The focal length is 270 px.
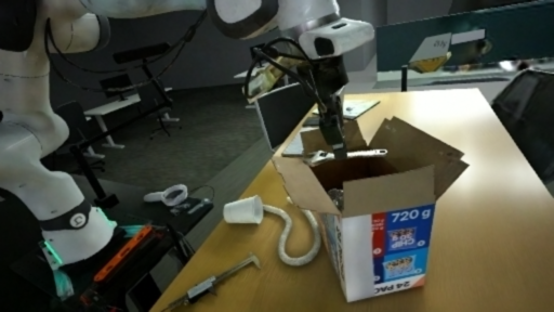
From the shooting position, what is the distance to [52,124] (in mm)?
653

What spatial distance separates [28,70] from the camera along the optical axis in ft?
1.763

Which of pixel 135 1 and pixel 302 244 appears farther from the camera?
pixel 302 244

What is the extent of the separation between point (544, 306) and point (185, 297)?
722 mm

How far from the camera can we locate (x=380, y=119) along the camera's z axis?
1.400 m

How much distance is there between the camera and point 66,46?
1.651 feet

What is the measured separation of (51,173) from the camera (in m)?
0.658

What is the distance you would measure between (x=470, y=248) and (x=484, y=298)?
129 millimetres

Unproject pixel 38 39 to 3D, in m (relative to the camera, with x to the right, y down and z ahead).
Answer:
(-0.405, -0.197, 0.454)

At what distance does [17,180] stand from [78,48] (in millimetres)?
335

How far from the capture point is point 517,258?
0.581 m

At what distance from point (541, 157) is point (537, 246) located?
639mm

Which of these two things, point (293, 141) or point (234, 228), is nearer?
point (234, 228)

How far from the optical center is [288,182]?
1.752 feet

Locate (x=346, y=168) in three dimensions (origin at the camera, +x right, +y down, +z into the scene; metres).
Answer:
(0.179, 0.032, 0.688)

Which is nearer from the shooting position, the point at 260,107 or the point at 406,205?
the point at 406,205

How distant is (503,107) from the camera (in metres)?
1.284
